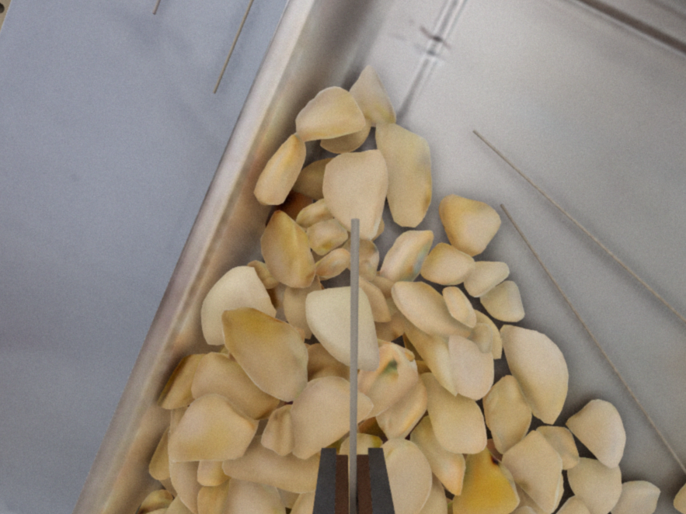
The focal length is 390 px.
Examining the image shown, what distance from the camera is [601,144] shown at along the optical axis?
0.196 m

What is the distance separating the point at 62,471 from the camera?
0.226m

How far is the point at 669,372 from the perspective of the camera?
0.688 feet

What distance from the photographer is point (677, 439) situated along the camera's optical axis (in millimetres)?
214

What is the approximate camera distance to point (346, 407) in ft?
0.507

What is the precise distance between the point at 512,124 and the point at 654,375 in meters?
0.156

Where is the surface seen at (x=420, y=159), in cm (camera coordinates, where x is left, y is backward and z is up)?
(-3.7, -18.3, 4.6)

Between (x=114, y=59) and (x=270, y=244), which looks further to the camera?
(x=114, y=59)

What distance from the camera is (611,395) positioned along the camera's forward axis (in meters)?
0.212

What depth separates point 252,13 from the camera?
0.195 metres

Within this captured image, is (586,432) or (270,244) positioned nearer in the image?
(270,244)

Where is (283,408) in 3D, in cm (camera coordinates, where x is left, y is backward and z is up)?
(2.6, -16.8, -6.5)

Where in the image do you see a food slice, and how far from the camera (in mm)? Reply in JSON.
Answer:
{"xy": [289, 242], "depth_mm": 167}

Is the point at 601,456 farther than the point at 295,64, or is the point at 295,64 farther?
the point at 601,456

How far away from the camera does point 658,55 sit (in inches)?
7.49

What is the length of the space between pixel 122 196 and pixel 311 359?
0.436 ft

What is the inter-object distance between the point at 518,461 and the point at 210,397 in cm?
14.8

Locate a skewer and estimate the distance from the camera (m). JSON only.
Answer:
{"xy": [353, 406], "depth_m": 0.080}

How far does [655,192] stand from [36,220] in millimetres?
325
